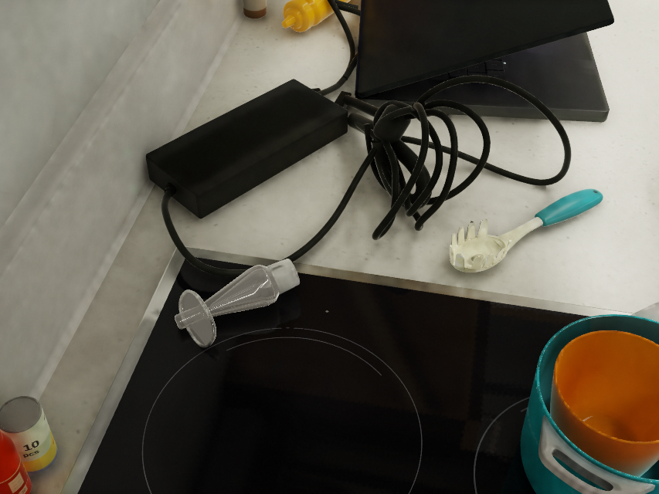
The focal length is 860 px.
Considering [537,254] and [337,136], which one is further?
[337,136]

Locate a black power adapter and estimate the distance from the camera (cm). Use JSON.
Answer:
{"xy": [223, 162], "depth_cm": 70.1}

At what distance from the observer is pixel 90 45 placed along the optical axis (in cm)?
62.3

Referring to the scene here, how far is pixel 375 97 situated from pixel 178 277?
271 mm

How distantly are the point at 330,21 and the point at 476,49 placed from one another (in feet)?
0.70

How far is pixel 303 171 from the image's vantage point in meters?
0.74

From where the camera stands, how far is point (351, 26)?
2.994 feet

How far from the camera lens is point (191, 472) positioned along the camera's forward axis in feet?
1.71

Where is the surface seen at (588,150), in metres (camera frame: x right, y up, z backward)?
(0.233, 0.086, -0.763)

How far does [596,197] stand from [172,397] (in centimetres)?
38.0

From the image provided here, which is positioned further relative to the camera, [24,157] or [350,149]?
[350,149]

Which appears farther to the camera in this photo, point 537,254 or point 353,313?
point 537,254

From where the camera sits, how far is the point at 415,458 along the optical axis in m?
0.53

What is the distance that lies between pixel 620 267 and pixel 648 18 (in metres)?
0.41

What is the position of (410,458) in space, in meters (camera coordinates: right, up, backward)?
(0.050, -0.132, -0.530)

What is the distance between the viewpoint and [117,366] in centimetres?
58.5

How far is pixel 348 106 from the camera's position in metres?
0.81

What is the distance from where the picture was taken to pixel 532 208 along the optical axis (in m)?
0.71
